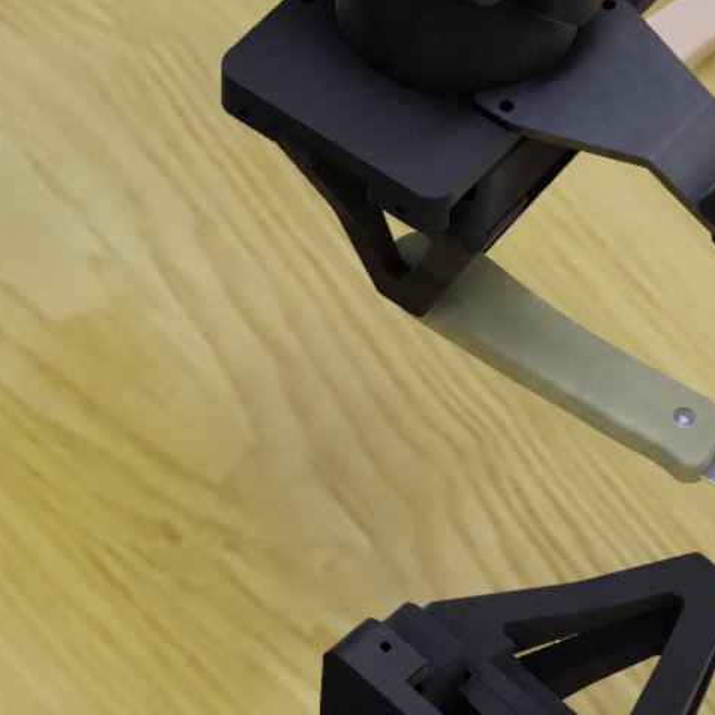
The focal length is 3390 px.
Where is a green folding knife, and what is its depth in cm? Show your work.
Position in the image: (495, 332)
Opposite edges: (562, 409), (606, 341)
Size in pixels = √((606 − 562)² + (409 − 341)²) = 81 px
Actual size ≈ 2.1 cm
Depth = focal length × actual size / size in pixels = 3390 × 2.1 / 81 = 87.9 cm
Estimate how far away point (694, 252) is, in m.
1.027
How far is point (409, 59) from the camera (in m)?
0.768
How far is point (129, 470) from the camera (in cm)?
98.0
